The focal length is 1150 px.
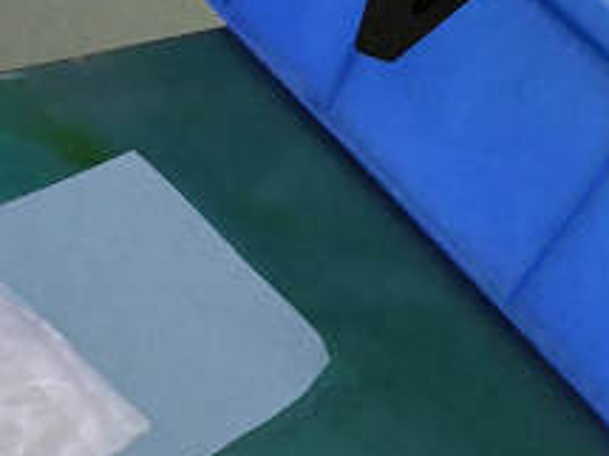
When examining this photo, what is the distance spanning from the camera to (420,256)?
60.5cm

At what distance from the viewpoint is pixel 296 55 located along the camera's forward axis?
0.671m

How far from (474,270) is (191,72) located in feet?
0.634

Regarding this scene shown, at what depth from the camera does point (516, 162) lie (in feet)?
1.889

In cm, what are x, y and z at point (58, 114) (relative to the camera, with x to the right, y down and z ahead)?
(-12.4, -5.7, 58.3)

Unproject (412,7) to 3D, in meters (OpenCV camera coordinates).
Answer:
(0.027, -0.055, 0.289)

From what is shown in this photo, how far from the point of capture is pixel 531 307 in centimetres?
59.0

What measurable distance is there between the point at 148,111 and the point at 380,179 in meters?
0.131

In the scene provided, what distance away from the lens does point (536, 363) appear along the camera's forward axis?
1.892 ft

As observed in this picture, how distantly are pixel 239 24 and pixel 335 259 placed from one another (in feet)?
0.609

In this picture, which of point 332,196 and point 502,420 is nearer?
point 502,420

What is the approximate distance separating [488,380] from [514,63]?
0.155 metres

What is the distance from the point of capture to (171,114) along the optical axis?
0.615m

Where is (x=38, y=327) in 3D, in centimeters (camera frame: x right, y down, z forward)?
(-10.7, 4.0, 46.2)

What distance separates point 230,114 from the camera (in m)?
0.634

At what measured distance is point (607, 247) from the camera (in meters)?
0.548

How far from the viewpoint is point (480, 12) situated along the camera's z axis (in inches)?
22.48

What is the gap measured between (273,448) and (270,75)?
26.7 cm

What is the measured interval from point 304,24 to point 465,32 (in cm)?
11.5
